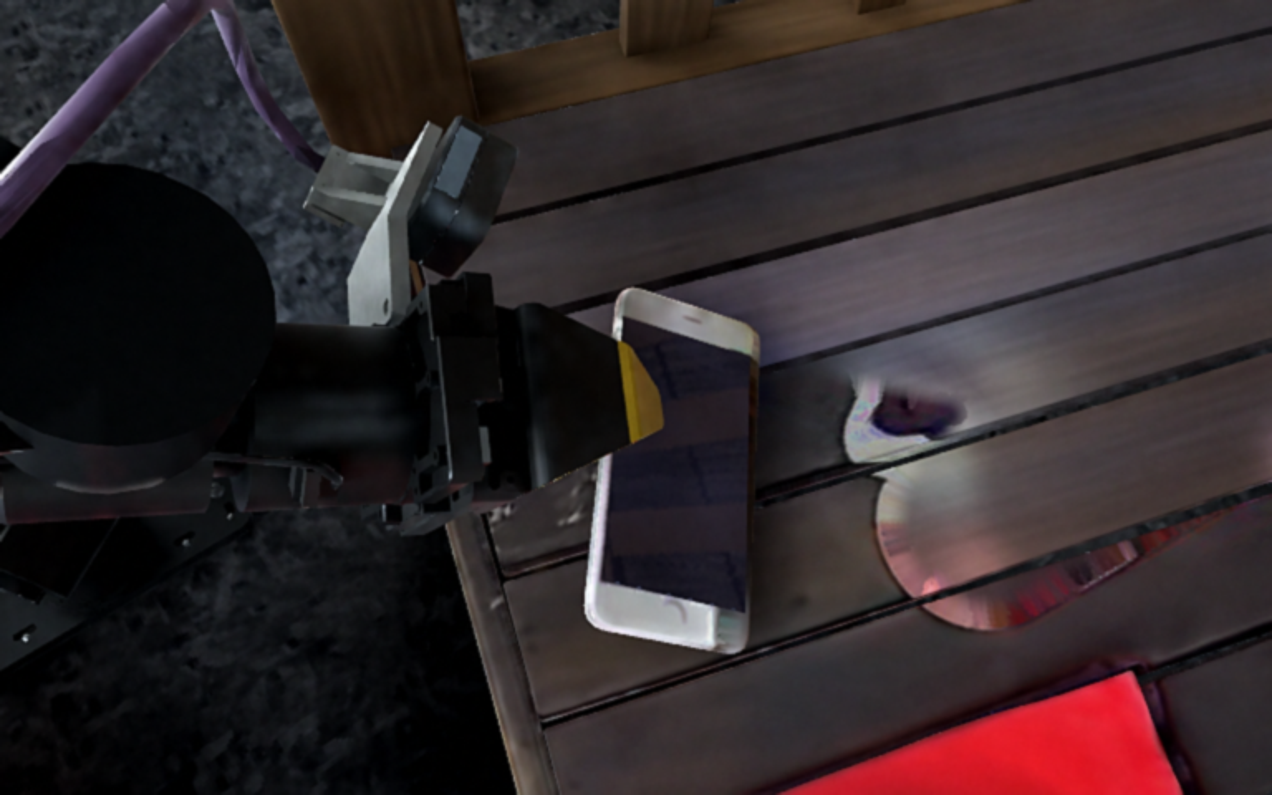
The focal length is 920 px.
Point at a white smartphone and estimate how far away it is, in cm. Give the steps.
Position in the image: (686, 572)
Edges: (664, 642), (699, 308)
Apparent span = √((699 − 664)² + (642 − 308)²) = 336 px
Actual span ≈ 13.0 cm
Depth = focal length × actual span ÷ apparent span = 920 × 13.0 ÷ 336 = 35.6 cm
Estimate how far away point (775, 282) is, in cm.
40.5
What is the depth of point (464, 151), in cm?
30.3
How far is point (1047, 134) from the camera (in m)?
0.441
